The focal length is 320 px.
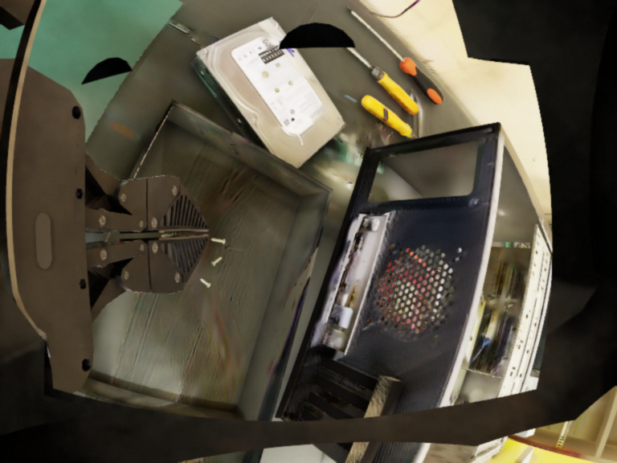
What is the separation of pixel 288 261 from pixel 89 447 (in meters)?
0.276

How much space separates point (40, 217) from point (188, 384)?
233 millimetres

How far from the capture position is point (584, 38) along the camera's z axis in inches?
0.37

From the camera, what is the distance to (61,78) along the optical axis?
18.1 cm

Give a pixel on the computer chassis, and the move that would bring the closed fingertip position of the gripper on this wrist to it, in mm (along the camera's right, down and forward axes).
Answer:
[480, 327], offset (367, 159, 258)

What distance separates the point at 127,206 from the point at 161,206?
0.029 metres

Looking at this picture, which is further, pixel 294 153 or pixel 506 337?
pixel 506 337

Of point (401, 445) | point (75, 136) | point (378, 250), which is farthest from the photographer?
point (378, 250)

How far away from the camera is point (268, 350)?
0.860 feet

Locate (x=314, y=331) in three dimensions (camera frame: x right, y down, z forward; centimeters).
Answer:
(0.6, 10.6, 32.6)

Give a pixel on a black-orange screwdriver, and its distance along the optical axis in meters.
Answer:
(430, 88), 0.437 meters

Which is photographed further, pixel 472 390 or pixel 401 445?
pixel 472 390

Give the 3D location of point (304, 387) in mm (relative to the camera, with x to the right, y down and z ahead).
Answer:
(-5, 160, 301)

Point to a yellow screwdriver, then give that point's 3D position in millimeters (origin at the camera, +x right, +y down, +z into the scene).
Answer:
[390,116], at (104, -148, 382)

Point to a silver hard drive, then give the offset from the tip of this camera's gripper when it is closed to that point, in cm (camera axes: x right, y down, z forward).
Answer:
(271, 112), offset (4.6, -10.8, 6.8)

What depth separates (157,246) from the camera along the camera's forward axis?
139mm

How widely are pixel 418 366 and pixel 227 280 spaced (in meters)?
0.172

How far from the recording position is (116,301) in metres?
0.210

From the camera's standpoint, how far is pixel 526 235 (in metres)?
0.432

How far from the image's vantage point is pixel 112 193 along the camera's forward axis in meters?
0.110

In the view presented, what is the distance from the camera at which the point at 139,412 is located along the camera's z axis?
16 mm
